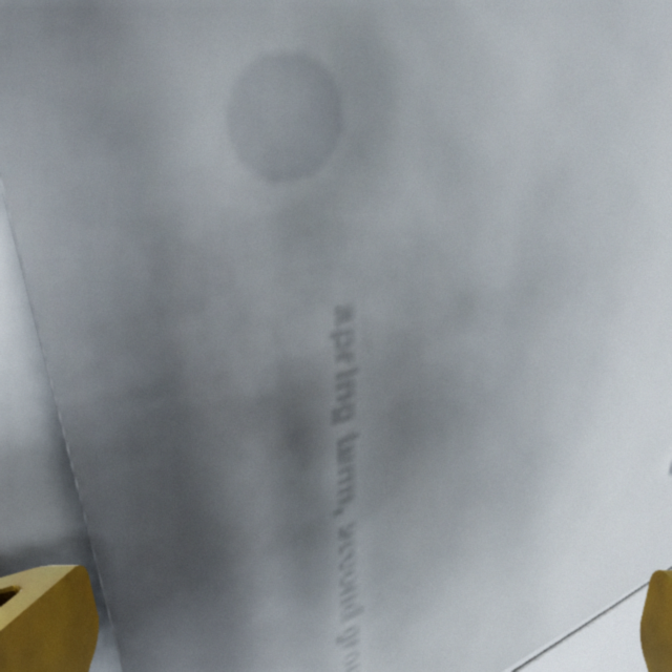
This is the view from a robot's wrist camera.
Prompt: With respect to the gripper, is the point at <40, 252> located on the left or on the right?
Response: Left

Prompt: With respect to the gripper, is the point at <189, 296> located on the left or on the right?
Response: Left

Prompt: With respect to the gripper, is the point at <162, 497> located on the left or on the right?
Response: Left

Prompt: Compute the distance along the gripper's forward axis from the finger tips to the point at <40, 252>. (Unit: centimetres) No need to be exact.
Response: About 1 centimetre

